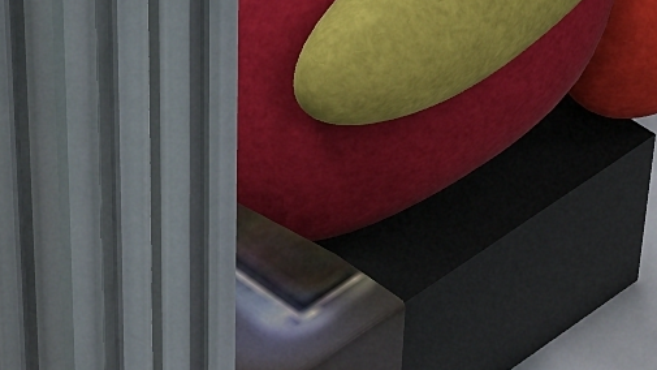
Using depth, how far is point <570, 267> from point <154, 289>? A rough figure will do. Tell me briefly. It comes to 0.34 m.
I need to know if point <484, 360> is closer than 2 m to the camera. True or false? true
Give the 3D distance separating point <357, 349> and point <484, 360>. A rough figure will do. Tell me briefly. Close to 0.12 m.
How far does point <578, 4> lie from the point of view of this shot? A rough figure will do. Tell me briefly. Point <578, 4> sits about 1.06 m away.
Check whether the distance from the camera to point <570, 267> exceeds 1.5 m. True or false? false
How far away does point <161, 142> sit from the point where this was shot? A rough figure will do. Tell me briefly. It's roughly 0.77 m from the lens.
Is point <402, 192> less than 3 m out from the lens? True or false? true
